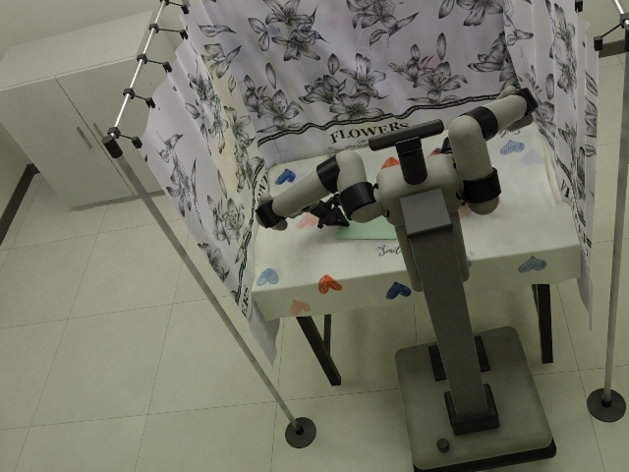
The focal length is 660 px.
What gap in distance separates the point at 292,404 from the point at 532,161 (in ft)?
4.45

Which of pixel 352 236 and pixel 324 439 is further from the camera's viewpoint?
pixel 324 439

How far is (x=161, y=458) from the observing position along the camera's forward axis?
274.8cm

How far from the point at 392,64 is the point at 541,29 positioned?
0.57 metres

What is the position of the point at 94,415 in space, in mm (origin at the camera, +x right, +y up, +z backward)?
(-992, -810, -2992)

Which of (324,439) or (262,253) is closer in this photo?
(262,253)

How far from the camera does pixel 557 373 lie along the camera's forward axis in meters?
2.51

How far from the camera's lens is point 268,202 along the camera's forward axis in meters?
1.82

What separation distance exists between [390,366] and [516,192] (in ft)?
3.10

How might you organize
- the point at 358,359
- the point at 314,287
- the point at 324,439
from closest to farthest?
1. the point at 314,287
2. the point at 324,439
3. the point at 358,359

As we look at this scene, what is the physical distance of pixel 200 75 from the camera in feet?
6.49

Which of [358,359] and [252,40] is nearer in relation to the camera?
[252,40]

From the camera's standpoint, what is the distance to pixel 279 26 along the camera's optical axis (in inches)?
84.54

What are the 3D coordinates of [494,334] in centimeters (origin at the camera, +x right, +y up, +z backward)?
(67.0, -36.7, -246.4)

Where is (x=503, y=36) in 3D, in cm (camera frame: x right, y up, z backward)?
(62.4, 65.6, -218.5)

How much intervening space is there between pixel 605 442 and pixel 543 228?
2.736ft

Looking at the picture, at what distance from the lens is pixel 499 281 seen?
2103 millimetres

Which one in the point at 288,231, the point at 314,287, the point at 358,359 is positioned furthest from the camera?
the point at 358,359

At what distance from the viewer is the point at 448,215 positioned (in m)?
1.53

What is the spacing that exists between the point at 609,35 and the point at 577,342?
6.113 feet

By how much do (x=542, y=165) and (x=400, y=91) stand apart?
545 mm

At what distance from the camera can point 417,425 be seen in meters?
2.32

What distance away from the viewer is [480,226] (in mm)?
2122
